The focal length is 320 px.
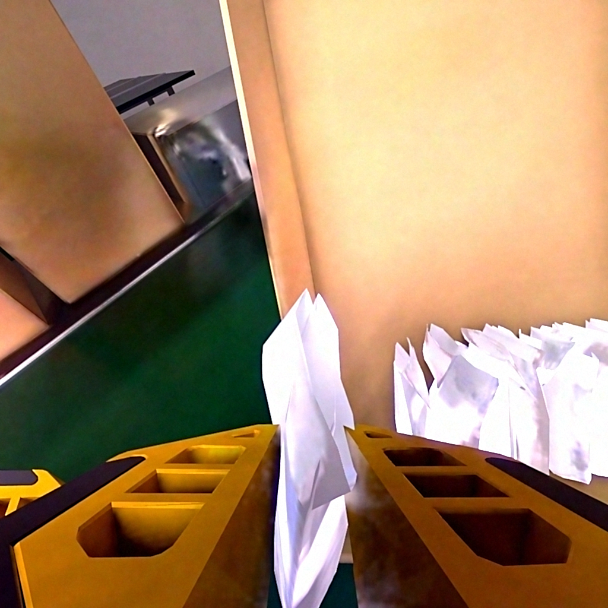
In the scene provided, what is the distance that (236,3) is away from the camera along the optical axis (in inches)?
6.71

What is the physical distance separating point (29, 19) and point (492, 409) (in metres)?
0.699

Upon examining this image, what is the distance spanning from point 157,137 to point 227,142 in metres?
0.140

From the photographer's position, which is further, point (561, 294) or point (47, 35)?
point (47, 35)

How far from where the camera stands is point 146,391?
40.7cm

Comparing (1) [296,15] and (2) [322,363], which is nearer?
(2) [322,363]

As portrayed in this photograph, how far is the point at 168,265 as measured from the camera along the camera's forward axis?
0.595 m

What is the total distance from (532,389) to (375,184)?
17.9 centimetres

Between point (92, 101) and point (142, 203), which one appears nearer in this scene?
point (92, 101)

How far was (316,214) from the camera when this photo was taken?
10.44 inches

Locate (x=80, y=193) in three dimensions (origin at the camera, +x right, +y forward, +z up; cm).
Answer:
(-37.1, 53.6, 18.3)

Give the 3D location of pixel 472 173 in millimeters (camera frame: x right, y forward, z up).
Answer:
(126, 240, 98)

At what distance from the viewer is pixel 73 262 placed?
1.843ft

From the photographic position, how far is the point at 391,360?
0.897 ft

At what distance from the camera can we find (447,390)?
23.7 cm

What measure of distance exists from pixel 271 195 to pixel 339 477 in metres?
0.156

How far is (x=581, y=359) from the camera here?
0.196 m

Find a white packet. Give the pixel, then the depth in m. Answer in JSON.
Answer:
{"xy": [310, 369], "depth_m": 0.102}
